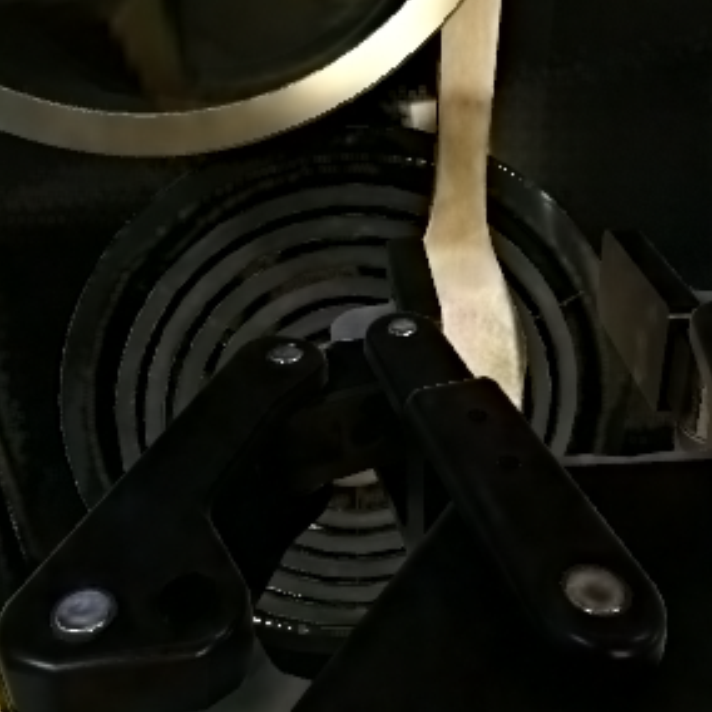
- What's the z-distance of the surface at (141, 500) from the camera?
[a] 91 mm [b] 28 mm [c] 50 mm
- a
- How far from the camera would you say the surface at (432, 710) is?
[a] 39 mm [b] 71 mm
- b
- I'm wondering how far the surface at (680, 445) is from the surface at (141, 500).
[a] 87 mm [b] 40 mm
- a
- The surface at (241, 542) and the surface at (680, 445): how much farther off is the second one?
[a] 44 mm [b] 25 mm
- b
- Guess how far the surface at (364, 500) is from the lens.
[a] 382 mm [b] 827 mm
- a
